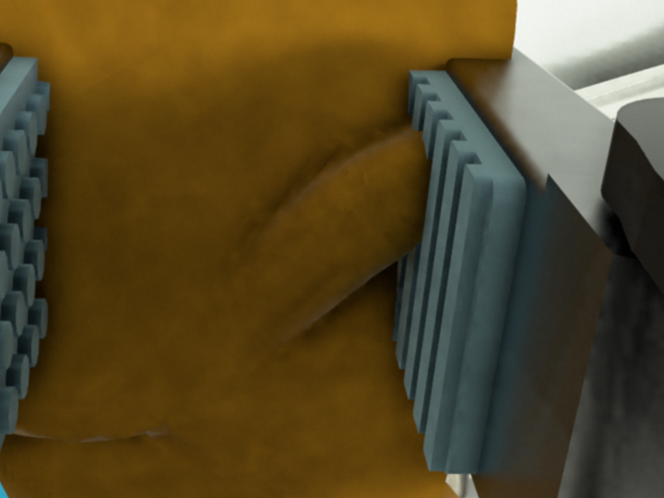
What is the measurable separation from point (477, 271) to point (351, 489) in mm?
35

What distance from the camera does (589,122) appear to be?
6.6 cm

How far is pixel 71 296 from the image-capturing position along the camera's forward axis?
0.077m

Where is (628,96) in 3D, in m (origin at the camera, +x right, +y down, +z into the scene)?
(0.088, -0.045, 0.296)

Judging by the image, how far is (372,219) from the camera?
0.071m

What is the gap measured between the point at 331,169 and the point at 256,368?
18 millimetres

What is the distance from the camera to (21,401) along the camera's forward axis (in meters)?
0.079

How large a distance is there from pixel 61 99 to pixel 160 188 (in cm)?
1.1

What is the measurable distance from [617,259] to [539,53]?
0.966ft

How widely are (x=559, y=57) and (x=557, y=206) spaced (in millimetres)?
289

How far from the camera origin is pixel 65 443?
0.082m

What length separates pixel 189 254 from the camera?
7.7 cm

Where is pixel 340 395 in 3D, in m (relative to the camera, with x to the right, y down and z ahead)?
(0.001, 0.013, 0.084)

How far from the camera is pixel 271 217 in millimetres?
77

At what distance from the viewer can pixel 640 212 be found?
4.4 cm

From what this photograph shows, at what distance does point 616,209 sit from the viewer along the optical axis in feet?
0.159

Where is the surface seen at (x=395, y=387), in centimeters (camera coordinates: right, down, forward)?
(0.5, 1.2, 8.5)
